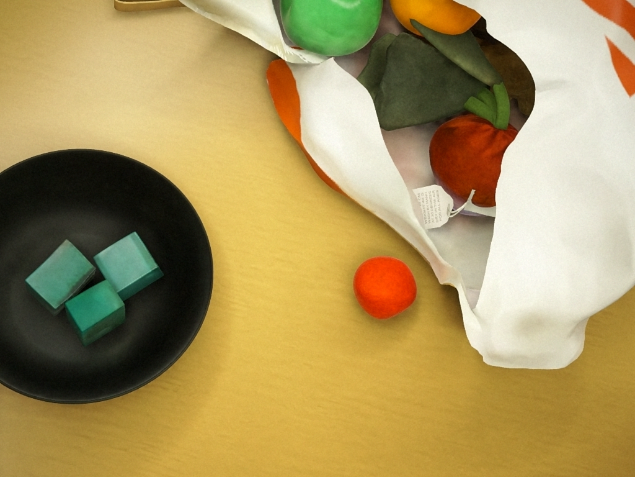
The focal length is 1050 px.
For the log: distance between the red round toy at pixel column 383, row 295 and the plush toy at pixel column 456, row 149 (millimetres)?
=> 118
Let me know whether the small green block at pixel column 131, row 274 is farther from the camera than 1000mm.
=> No
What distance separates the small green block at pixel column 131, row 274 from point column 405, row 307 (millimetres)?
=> 194
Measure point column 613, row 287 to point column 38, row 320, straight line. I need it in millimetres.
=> 388
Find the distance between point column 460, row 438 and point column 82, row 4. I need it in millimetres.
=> 435
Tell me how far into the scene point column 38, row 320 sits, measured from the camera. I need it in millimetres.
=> 721
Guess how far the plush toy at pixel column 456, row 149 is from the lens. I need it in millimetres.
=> 753
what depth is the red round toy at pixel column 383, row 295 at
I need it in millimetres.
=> 736
